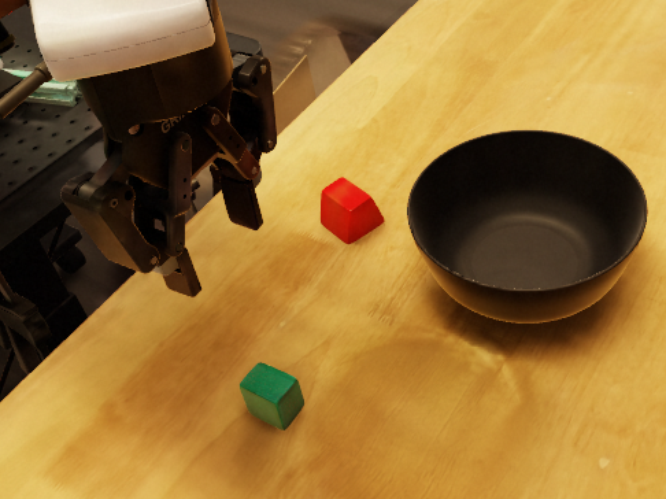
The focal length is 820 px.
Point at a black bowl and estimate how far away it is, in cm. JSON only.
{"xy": [535, 204], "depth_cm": 67.2}
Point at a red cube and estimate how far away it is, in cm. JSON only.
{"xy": [350, 200], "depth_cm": 66.5}
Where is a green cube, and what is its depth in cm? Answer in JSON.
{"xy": [265, 398], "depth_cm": 53.6}
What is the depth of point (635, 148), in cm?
72.3
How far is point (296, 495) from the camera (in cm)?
52.2
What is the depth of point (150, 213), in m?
0.45
